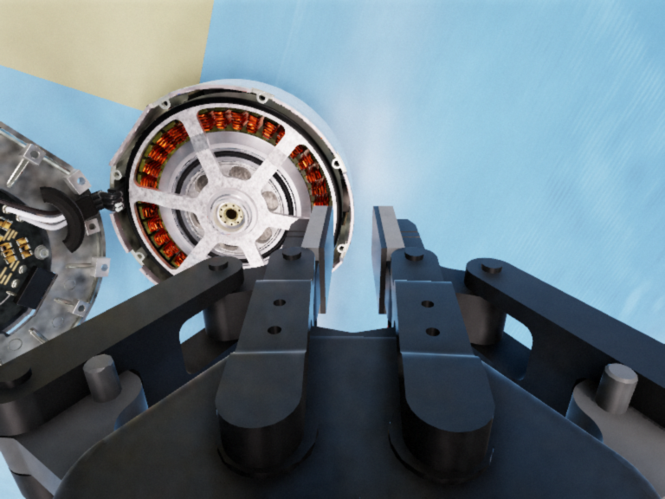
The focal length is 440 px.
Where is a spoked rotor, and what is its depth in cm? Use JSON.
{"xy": [245, 209], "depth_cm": 16.9}
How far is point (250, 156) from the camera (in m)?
0.17
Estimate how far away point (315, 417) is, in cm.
6.8
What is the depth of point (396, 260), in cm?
11.4
